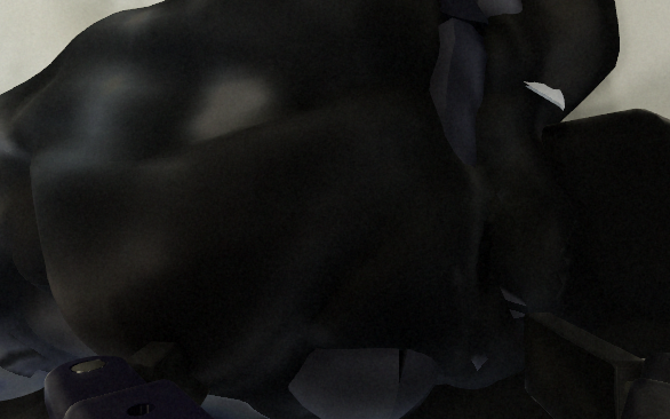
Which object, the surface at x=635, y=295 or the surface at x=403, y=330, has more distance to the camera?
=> For the surface at x=635, y=295 versus the surface at x=403, y=330, the deeper object is the surface at x=635, y=295.
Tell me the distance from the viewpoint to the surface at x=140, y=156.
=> From the viewpoint of this photo, the surface at x=140, y=156 is 9.6 centimeters away.
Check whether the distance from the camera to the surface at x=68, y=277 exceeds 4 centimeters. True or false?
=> True.
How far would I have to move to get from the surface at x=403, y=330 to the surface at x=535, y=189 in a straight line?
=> Measured point to point, the surface at x=403, y=330 and the surface at x=535, y=189 are 6.8 centimeters apart.
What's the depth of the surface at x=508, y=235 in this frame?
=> The surface at x=508, y=235 has a depth from the camera of 13.0 centimeters.
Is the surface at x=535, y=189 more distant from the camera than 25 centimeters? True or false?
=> False.
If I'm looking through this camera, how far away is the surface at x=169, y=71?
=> Relative to the camera, the surface at x=169, y=71 sits at a depth of 11.2 centimeters.
